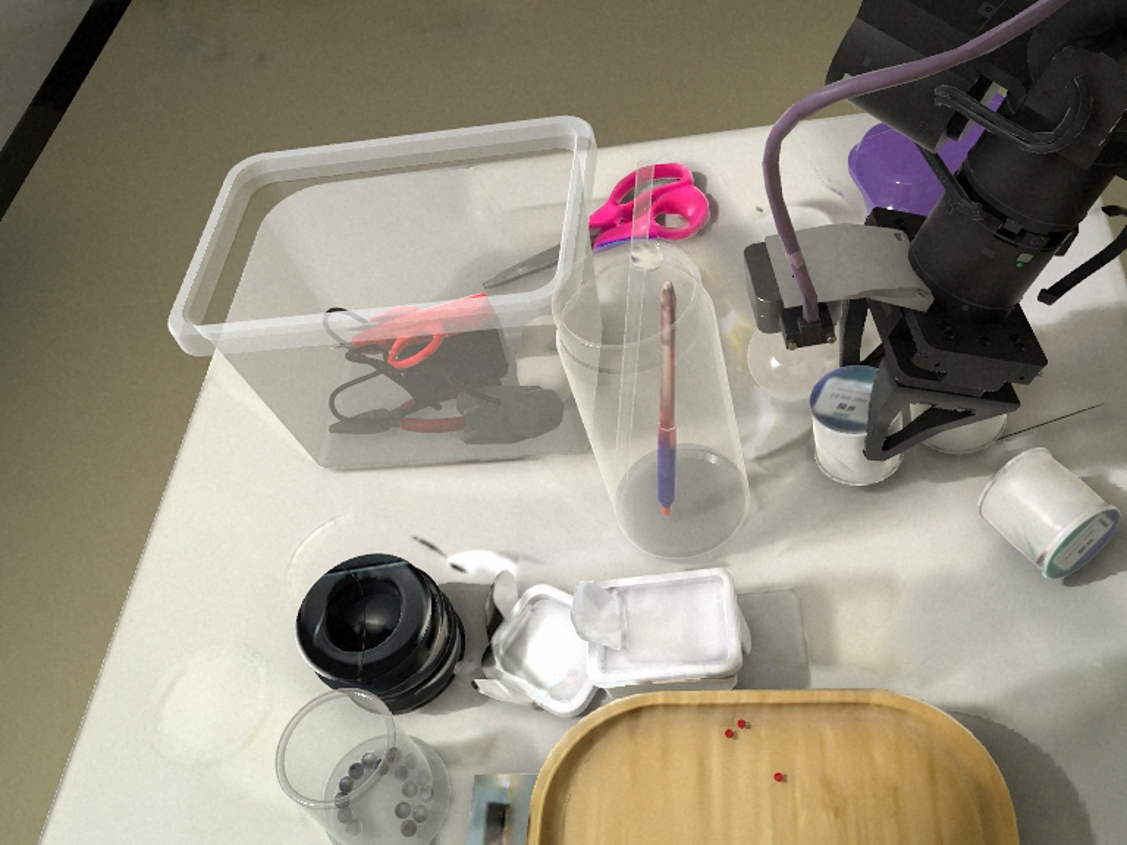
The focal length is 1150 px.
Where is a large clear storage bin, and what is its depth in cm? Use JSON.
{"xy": [468, 390], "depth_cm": 65.5}
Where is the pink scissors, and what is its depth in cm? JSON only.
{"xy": [681, 197], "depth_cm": 81.3}
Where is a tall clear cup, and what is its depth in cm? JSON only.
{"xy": [668, 454], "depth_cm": 55.8}
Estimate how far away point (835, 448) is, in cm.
61.6
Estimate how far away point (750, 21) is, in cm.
224.7
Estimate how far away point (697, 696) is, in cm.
54.4
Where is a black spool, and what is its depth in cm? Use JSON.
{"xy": [373, 603], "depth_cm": 62.1}
